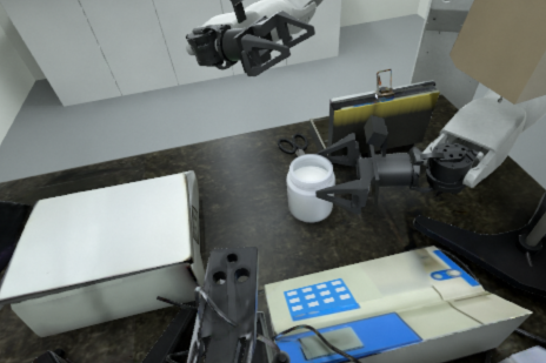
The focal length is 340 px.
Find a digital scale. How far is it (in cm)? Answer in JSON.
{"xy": [71, 308], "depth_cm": 48.5}
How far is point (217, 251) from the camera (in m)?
0.30
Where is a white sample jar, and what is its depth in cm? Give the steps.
Location: (311, 169)
Edges: (311, 153), (311, 221)
Apparent span = 221 - 153 = 68 px
Real span ≈ 12.7 cm
Depth = focal length * real span / apparent span = 340 * 12.7 / 68 = 63.5 cm
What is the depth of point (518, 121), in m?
0.55
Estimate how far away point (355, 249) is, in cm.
59.4
